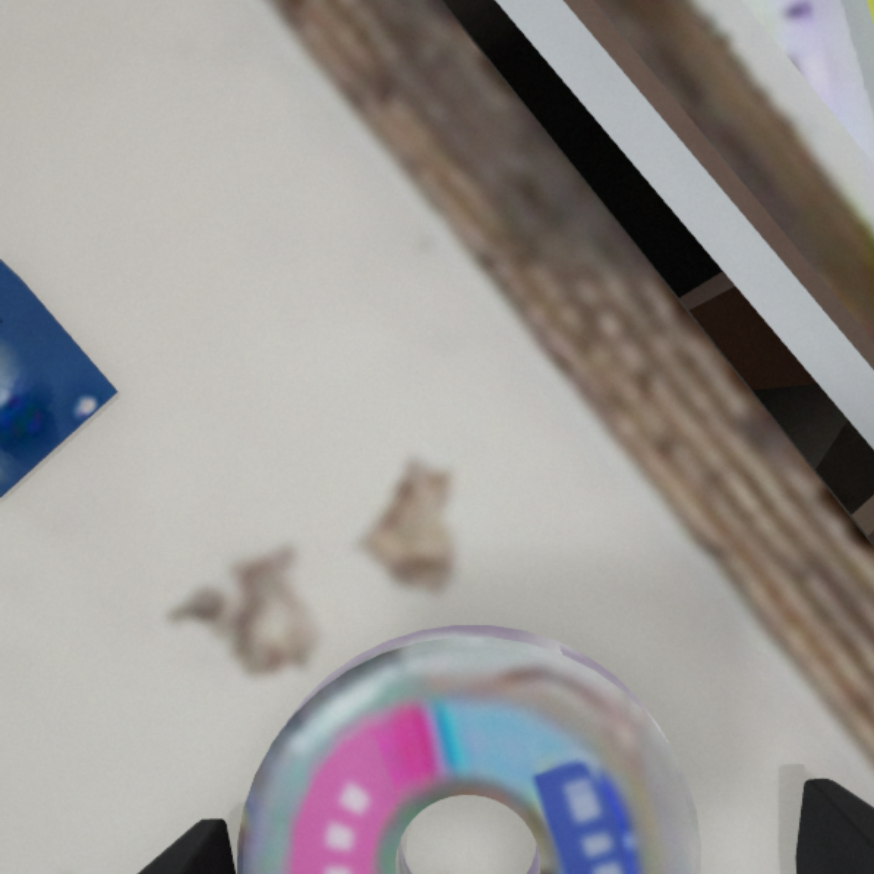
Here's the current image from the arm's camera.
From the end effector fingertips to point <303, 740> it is 0.03 m.
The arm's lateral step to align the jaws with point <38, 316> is 0.06 m left.
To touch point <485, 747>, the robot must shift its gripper 0.00 m left, 0.01 m up and 0.01 m forward.
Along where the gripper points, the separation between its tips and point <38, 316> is 0.03 m.
